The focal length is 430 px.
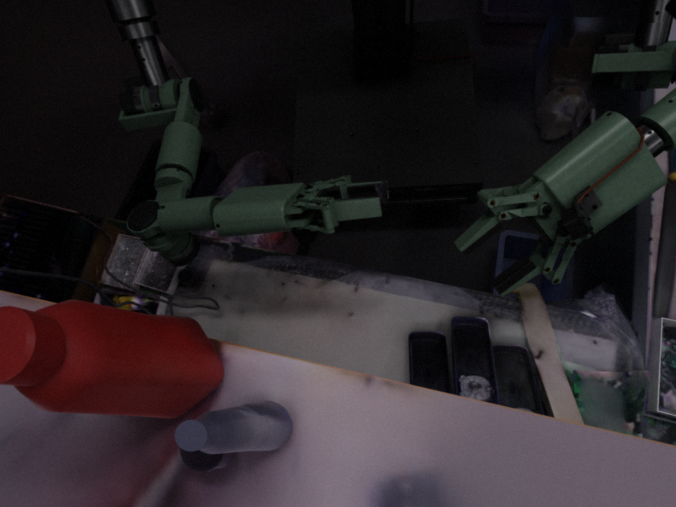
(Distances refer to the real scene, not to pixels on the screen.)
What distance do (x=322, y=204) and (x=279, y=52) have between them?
64.23 inches

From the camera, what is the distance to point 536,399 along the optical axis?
0.659m

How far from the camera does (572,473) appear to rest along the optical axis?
25.8 cm

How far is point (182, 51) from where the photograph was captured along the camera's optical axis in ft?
6.409

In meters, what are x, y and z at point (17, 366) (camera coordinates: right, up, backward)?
(-0.118, -0.042, -0.161)

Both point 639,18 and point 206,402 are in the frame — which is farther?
point 639,18

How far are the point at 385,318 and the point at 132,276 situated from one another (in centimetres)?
49.5

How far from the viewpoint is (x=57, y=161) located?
1.847 meters

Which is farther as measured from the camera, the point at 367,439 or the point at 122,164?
the point at 122,164

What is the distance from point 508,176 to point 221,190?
39.47 inches

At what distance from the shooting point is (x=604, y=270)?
1.405 meters

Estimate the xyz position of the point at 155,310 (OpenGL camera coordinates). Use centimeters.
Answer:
(-34.6, -10.7, -82.6)

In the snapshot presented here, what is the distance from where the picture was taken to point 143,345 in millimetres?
221

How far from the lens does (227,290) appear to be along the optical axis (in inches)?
32.60

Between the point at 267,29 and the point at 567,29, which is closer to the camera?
the point at 567,29

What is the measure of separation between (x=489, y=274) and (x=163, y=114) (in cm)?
110.7

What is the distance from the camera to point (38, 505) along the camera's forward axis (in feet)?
0.959
